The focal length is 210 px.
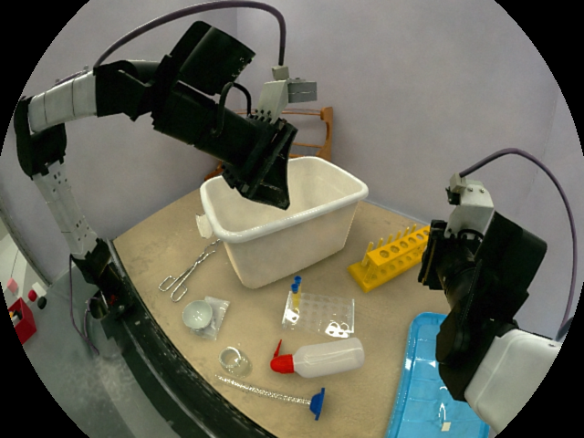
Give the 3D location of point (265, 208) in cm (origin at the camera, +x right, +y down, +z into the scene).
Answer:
(-7.4, -2.9, 56.0)

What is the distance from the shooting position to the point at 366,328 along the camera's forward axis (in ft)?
1.143

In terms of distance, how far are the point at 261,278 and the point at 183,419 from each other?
1.056ft

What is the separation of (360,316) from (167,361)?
393 millimetres

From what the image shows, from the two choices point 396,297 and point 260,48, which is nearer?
point 396,297

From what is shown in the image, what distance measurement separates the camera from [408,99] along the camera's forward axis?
470 mm

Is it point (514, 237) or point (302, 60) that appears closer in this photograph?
point (514, 237)

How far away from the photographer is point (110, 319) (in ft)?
1.000

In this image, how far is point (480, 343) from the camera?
74 mm

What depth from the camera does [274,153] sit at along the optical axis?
218 mm

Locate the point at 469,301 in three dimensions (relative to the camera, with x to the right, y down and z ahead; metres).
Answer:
(0.135, 0.063, 0.106)

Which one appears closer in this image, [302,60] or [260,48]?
[302,60]

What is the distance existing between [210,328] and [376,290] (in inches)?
14.25

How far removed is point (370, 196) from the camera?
72.8 cm

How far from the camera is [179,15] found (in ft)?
0.222

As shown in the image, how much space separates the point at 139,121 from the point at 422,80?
0.903 meters

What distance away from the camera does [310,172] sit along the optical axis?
56.9cm
